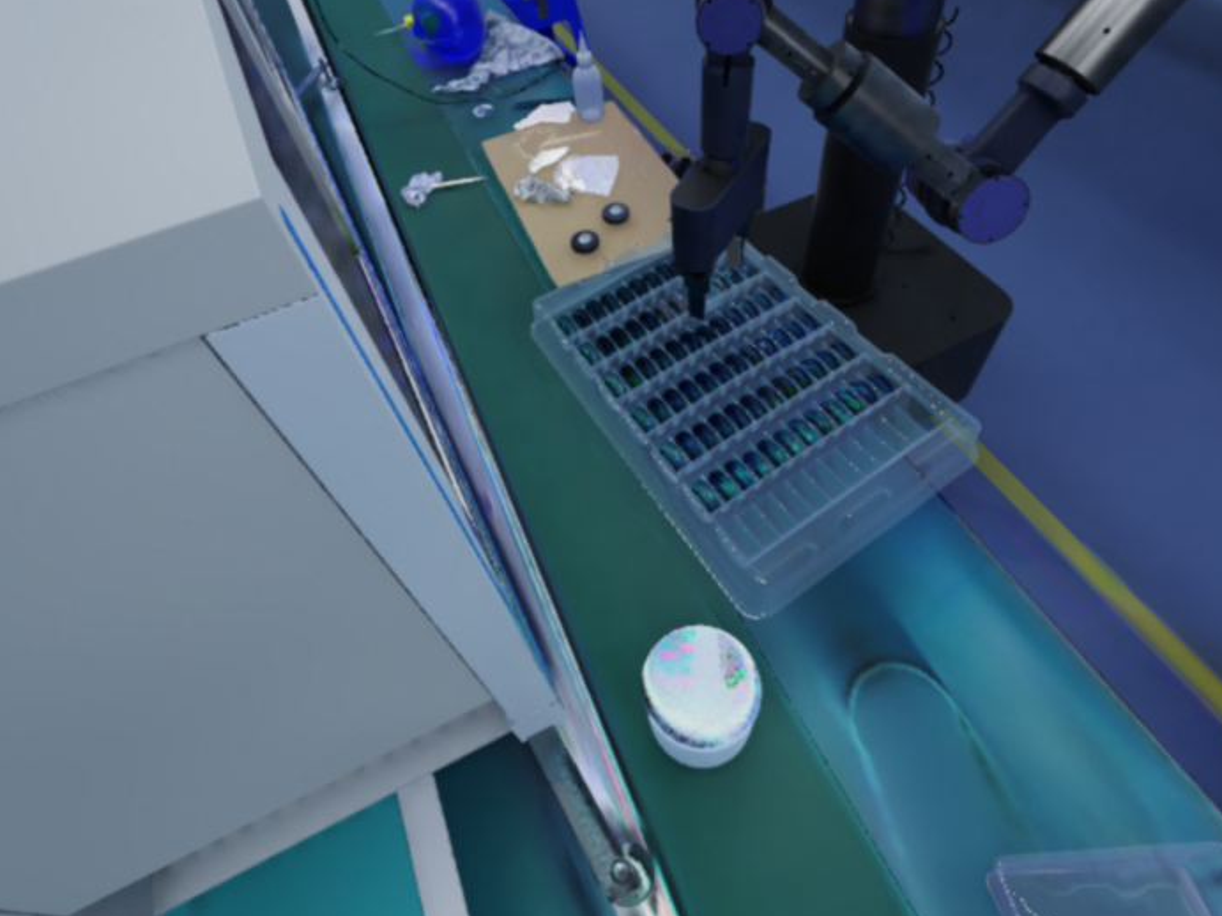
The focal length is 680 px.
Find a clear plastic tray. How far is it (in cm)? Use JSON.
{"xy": [865, 462], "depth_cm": 74.6}
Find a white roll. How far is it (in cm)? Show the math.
Pixel: (706, 681)
Endpoints: (701, 626), (701, 767)
Span in pixels = 767 - 626 = 141 px
Real span ≈ 11.7 cm
Distance from the camera = focal length · real span / span in pixels = 680 · 11.7 / 141 = 56.4 cm
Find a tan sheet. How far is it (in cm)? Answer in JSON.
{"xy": [618, 135], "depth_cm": 120.8}
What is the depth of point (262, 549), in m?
0.310
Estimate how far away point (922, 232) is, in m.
1.645
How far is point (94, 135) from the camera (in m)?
0.240
